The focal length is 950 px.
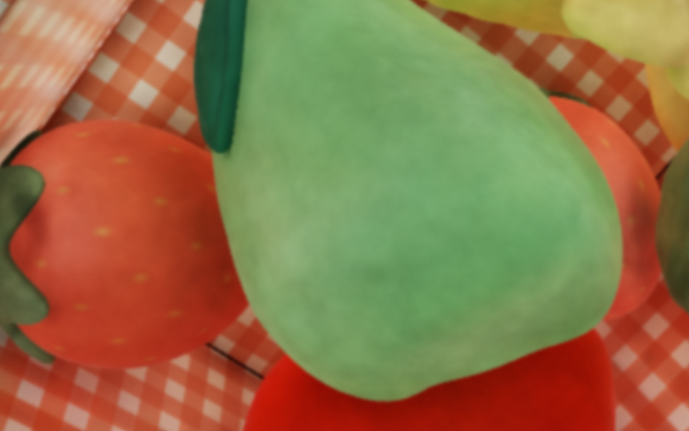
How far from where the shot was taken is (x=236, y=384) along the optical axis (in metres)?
0.242

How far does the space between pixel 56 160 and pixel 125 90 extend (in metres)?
0.039

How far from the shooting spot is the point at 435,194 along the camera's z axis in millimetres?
127

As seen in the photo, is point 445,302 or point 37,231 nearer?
point 445,302

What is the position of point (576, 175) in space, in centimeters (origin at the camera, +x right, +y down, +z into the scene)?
(3.2, -0.5, 13.1)

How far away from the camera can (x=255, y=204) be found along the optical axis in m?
0.142

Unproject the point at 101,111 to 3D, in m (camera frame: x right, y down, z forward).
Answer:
(-0.055, -0.023, 0.213)

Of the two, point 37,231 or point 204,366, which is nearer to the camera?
point 37,231

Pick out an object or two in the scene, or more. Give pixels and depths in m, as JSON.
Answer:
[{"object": "green toy", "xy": [304, 68], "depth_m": 0.138}, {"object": "plush strawberry", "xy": [96, 214], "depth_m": 0.172}]

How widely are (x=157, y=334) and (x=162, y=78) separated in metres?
0.063

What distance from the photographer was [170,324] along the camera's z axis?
0.589 ft

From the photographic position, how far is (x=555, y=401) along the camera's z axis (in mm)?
171

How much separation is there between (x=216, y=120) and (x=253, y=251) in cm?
2.1

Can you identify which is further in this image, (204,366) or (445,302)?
(204,366)

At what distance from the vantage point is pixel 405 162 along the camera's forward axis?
0.425ft

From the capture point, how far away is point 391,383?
5.80 inches

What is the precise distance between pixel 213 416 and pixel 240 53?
112mm

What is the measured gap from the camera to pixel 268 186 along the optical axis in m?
0.141
